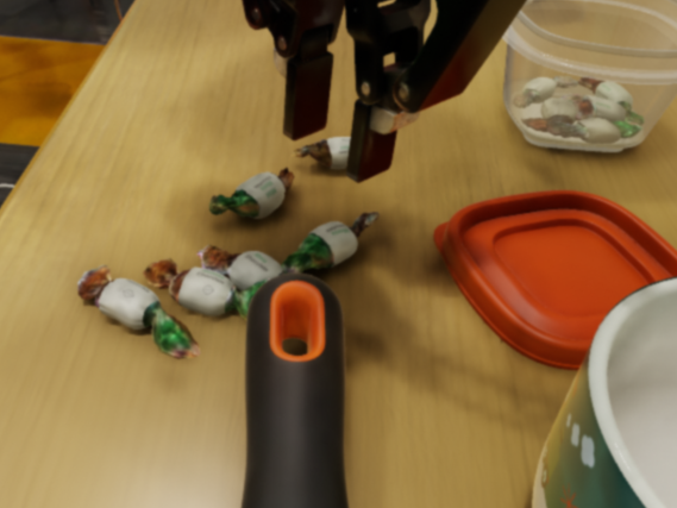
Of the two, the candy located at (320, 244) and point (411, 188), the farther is point (411, 188).
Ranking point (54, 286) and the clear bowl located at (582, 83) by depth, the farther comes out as the clear bowl located at (582, 83).
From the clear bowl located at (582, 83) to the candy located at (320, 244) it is 7.3 inches.
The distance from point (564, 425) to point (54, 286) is 9.0 inches.
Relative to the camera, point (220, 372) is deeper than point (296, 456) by 2.4 inches.
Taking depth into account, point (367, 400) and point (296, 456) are 2.5 inches apart.
